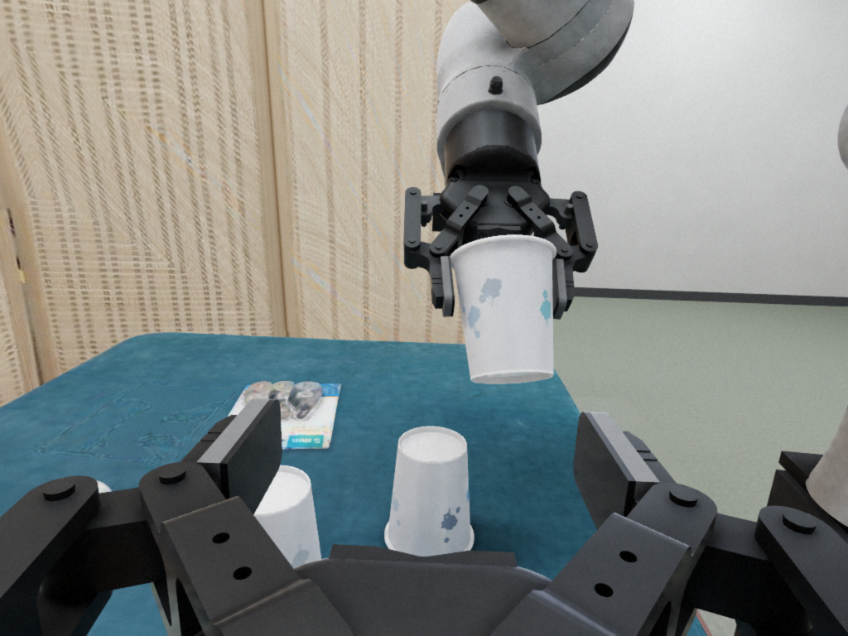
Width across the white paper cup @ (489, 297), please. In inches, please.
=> Approx. 2.3 in
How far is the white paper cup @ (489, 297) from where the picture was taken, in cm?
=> Approx. 31.7 cm
